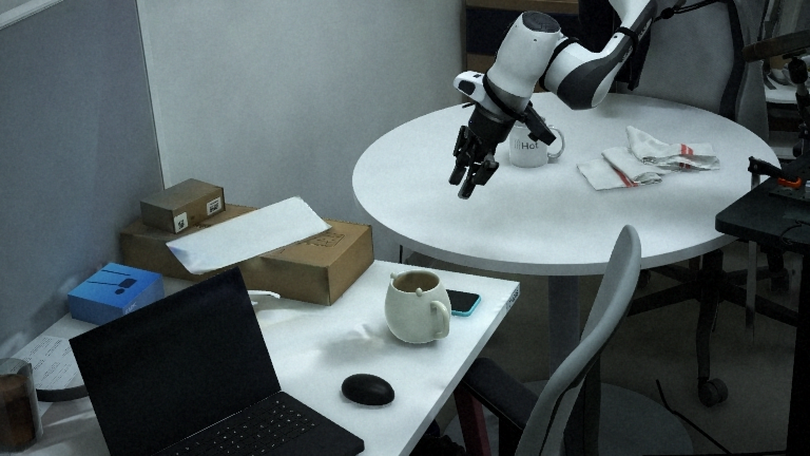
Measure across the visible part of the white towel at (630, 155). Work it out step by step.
Actual span ≈ 31.3 cm
Opposite edges: (575, 165), (710, 143)
Span in pixels = √((710 - 575)² + (165 - 143)²) = 137 px
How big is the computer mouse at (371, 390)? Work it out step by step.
Actual span ≈ 9.0 cm
Opposite edges: (341, 383), (395, 396)
Span in pixels = √((395 - 341)² + (396 - 383)²) = 56 px
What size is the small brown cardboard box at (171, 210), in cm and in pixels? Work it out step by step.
Actual span ≈ 16.7 cm
Opposite edges: (143, 223), (223, 188)
Span in pixels = √((223 - 143)² + (223 - 188)²) = 87 px
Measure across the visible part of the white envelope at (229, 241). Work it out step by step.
Actual span ≈ 27.9 cm
Opposite edges: (178, 260), (315, 212)
Span in pixels = √((315 - 178)² + (260 - 212)²) = 145 px
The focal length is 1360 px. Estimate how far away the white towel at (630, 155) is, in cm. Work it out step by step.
Depth = focal length × actual span / span in pixels = 1360 × 31.3 / 137 = 310.7 cm
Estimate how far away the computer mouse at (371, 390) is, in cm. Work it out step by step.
Depth = focal length × actual span / span in pixels = 1360 × 9.0 / 56 = 218.6 cm
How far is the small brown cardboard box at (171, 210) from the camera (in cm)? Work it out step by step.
Depth = focal length × actual span / span in pixels = 1360 × 16.7 / 87 = 261.1 cm
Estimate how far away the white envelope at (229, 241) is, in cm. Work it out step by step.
Depth = focal length × actual span / span in pixels = 1360 × 27.9 / 145 = 261.7 cm
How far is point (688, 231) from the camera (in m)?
2.609
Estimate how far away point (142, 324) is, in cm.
203.4
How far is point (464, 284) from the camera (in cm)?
247.8
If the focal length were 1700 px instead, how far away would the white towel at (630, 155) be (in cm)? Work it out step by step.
Depth = focal length × actual span / span in pixels = 1700 × 31.3 / 137 = 388.4 cm
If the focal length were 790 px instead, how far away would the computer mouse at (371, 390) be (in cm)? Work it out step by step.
Depth = focal length × actual span / span in pixels = 790 × 9.0 / 56 = 127.0 cm
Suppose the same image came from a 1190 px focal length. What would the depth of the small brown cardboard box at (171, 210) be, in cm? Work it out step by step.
Depth = focal length × actual span / span in pixels = 1190 × 16.7 / 87 = 228.4 cm
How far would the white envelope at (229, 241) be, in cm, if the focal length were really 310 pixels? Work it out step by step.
Depth = focal length × actual span / span in pixels = 310 × 27.9 / 145 = 59.6 cm
